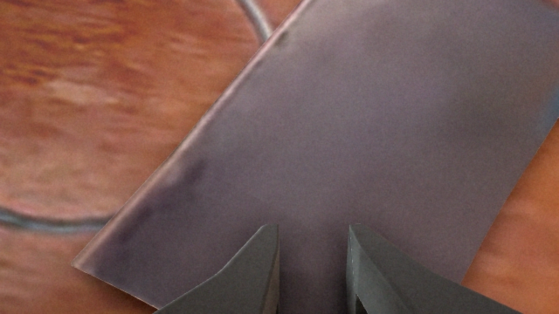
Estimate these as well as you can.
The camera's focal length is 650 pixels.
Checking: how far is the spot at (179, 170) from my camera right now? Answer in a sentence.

Its depth is about 14.2 centimeters.

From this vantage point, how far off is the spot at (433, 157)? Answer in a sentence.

It's about 14.0 centimeters away.

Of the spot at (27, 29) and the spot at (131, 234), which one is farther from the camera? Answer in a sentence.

The spot at (27, 29) is further.

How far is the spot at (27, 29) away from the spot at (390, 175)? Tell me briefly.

About 9.8 centimeters apart.

